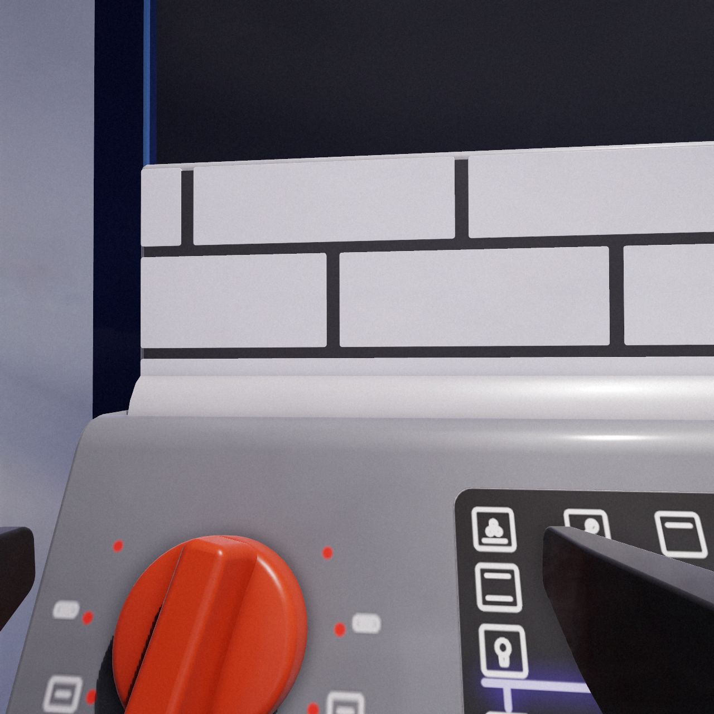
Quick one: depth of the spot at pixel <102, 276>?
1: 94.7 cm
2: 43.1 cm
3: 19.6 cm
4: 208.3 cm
1
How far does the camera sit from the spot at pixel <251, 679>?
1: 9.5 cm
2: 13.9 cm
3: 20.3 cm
1
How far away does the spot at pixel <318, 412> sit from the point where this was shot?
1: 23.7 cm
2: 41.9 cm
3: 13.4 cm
3
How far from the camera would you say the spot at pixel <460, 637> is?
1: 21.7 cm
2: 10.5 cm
2
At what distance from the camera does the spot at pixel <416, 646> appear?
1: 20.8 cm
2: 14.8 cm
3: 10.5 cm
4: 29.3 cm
3
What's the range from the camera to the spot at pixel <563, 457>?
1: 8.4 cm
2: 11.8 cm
2
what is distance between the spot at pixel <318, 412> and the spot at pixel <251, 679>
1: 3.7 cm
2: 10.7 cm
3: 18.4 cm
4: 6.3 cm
4
